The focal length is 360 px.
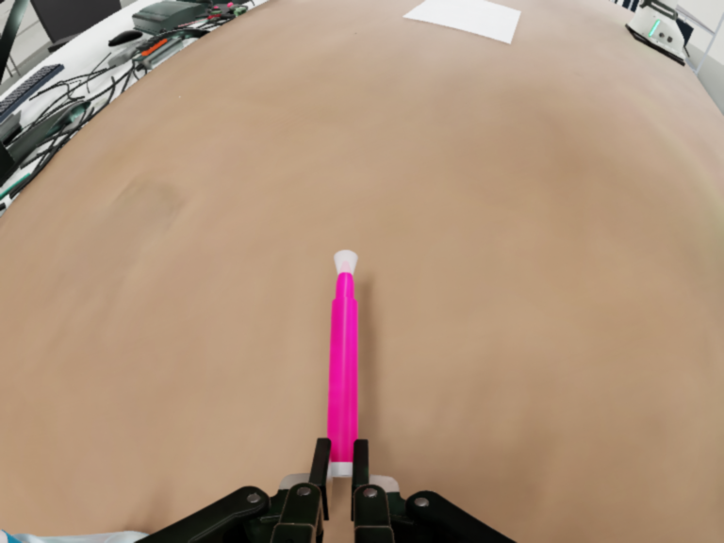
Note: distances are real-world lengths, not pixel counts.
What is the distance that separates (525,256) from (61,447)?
40.8cm

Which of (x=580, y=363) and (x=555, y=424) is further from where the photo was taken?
(x=580, y=363)

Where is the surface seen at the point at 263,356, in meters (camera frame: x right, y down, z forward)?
(-0.067, 0.058, 0.233)

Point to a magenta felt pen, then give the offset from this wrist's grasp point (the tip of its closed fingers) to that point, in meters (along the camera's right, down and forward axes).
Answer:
(347,356), offset (0.002, -0.046, 0.018)

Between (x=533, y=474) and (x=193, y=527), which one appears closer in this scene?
(x=193, y=527)

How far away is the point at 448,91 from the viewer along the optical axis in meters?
0.408

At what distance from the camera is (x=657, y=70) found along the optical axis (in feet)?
1.921

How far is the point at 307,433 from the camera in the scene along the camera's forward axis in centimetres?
20.7

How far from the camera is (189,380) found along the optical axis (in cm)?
22.1

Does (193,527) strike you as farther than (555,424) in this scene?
No

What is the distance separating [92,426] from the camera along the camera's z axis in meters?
0.196

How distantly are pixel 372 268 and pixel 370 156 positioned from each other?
12.9 centimetres

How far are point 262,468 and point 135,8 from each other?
137.5cm

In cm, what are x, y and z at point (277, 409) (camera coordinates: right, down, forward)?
(-5.4, 8.9, 21.4)

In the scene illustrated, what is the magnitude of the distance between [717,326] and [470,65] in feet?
1.551

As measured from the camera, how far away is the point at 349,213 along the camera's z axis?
29.8 centimetres

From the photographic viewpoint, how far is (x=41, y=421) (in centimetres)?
19.1

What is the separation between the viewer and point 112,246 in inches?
11.05
